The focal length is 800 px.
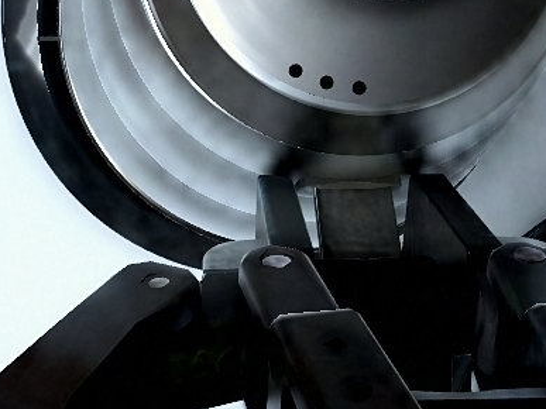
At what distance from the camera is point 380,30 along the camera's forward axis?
0.470 feet

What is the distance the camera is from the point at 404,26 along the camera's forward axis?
14.4cm

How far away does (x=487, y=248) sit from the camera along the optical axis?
13.9 cm

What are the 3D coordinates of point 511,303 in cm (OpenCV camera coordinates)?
(3.4, 1.4, 11.8)

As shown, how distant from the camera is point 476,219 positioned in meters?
0.149

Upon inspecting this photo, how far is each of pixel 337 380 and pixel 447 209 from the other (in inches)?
2.74

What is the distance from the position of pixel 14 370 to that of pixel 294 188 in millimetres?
77

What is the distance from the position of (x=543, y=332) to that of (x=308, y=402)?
34mm

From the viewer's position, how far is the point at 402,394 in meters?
0.089

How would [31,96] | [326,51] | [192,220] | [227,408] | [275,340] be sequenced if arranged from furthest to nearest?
[227,408] → [31,96] → [192,220] → [326,51] → [275,340]

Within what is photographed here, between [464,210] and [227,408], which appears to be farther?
[227,408]

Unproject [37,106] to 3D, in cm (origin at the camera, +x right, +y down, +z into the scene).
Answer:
(-8.5, -3.5, 28.2)

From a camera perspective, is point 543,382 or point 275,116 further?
point 275,116

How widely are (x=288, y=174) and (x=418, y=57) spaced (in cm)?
3.6

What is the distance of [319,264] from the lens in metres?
0.151

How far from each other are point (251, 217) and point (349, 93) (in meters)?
0.079

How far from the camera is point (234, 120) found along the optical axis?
153 millimetres

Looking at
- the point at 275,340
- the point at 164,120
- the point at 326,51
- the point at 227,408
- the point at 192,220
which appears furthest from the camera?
the point at 227,408

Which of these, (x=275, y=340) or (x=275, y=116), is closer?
(x=275, y=340)

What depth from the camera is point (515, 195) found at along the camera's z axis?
323 mm

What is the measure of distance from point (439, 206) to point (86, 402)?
0.083 metres

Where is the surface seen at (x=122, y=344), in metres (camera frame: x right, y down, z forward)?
(-0.020, 0.018, 0.103)

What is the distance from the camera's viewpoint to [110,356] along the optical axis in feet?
0.330
